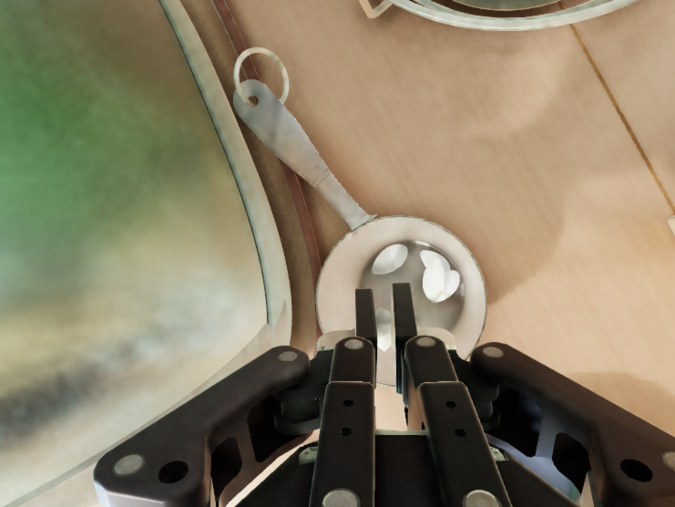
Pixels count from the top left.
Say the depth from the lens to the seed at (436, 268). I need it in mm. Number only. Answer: 216
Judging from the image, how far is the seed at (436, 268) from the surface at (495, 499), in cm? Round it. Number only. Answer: 14
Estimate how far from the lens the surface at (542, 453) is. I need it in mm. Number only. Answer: 122
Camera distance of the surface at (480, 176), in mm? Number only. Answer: 219
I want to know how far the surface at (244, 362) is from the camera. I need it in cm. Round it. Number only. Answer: 19
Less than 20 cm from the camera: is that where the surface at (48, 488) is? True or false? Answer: true
